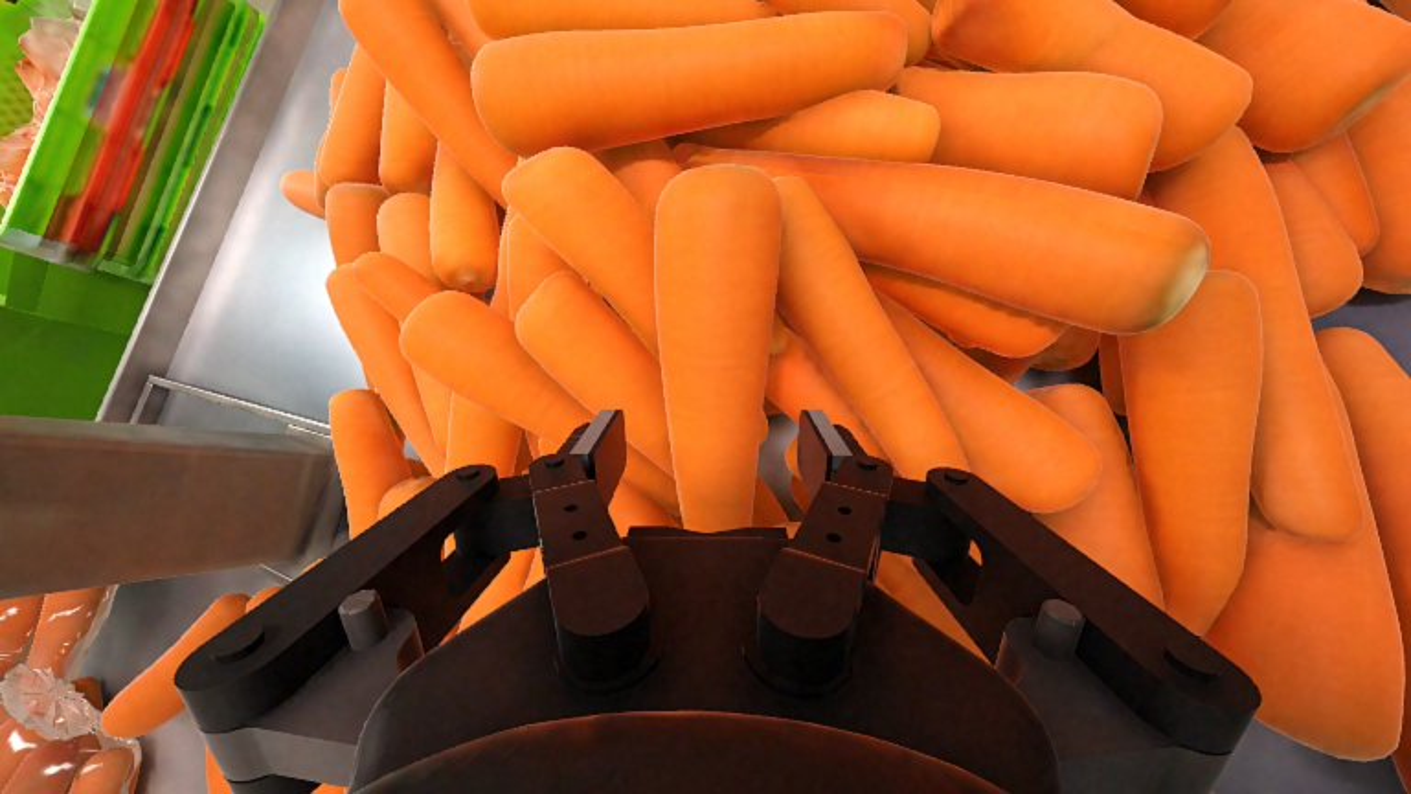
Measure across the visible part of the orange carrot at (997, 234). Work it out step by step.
Actual size ~ 18.7 cm
Endpoints: (695, 154), (1197, 288)
Apparent size = sqrt((1197 - 695)**2 + (288 - 154)**2) = 520 px
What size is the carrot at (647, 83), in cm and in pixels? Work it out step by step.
Actual size ~ 17.5 cm
Endpoints: (474, 100), (905, 60)
Apparent size = sqrt((905 - 474)**2 + (100 - 60)**2) = 433 px
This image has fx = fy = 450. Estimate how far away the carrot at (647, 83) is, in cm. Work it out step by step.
Depth = focal length * actual size / apparent size = 450 * 17.5 / 433 = 18.2 cm
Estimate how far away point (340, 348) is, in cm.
45.9
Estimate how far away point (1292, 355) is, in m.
0.171
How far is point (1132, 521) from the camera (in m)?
0.196
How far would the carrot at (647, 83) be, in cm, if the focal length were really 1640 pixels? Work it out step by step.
Depth = focal length * actual size / apparent size = 1640 * 17.5 / 433 = 66.3 cm
